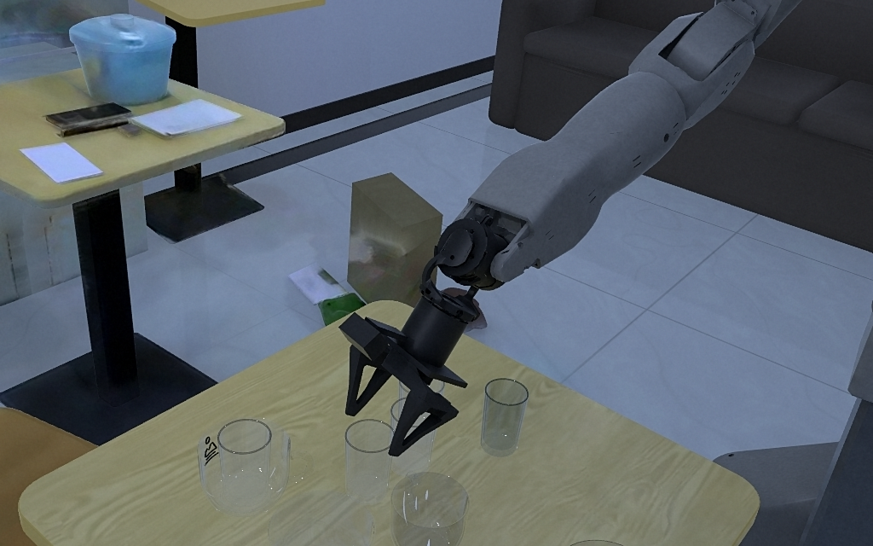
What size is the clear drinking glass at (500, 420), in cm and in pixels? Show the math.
Physical span ≈ 9.2 cm
Edges: (494, 456), (509, 378)
Span in the image = √((509 - 494)² + (456 - 378)²) = 79 px
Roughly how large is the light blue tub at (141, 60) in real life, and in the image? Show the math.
Physical span ≈ 19.2 cm
Edges: (78, 58), (170, 58)
Span in the image = 170 - 78 = 92 px
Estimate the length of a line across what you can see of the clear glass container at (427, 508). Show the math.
Physical span ≈ 7.8 cm
Edges: (390, 508), (469, 508)
Span in the image = 469 - 390 = 79 px
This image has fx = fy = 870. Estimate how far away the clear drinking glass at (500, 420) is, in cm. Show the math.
Distance from the camera = focal length × physical span / span in the image = 870 × 9.2 / 79 = 101.3 cm
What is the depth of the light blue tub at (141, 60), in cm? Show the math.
Distance from the camera = focal length × physical span / span in the image = 870 × 19.2 / 92 = 181.6 cm
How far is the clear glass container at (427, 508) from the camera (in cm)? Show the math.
Distance from the camera = focal length × physical span / span in the image = 870 × 7.8 / 79 = 85.9 cm
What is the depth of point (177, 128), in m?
1.821
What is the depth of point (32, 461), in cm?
142.3
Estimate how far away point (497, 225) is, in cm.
97.0
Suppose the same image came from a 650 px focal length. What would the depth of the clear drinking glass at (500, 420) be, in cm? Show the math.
Distance from the camera = focal length × physical span / span in the image = 650 × 9.2 / 79 = 75.7 cm
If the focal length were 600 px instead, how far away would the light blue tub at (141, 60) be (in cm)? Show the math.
Distance from the camera = focal length × physical span / span in the image = 600 × 19.2 / 92 = 125.2 cm
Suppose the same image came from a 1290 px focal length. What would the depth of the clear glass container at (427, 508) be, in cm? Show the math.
Distance from the camera = focal length × physical span / span in the image = 1290 × 7.8 / 79 = 127.4 cm
